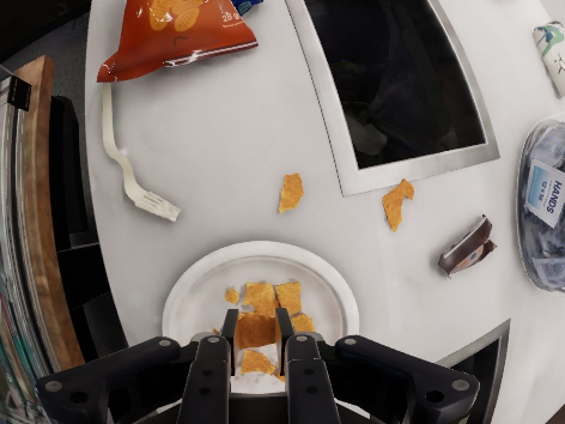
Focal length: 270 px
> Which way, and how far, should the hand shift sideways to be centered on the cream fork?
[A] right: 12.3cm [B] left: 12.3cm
[B]
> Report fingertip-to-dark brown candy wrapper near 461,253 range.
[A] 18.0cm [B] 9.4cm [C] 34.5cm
[A]
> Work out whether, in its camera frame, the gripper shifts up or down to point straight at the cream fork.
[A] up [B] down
[A]
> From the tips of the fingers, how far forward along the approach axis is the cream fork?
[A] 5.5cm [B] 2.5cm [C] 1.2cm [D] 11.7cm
[A]
